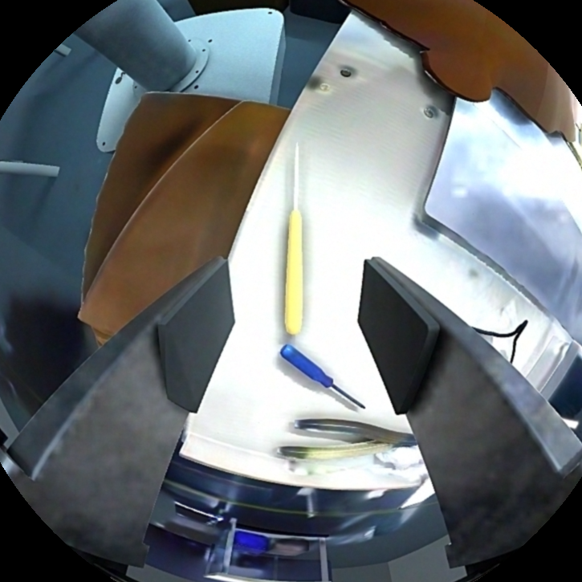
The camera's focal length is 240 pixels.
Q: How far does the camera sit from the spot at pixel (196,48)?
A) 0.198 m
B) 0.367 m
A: B) 0.367 m
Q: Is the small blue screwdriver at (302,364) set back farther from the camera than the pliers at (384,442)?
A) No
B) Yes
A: A) No
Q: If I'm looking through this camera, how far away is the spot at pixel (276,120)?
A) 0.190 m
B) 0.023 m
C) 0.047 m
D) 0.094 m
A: A) 0.190 m
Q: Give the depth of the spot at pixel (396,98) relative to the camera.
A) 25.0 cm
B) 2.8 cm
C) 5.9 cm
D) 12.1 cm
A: D) 12.1 cm
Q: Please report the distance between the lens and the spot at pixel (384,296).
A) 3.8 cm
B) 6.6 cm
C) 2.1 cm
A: B) 6.6 cm
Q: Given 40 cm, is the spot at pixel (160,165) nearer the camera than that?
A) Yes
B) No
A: A) Yes
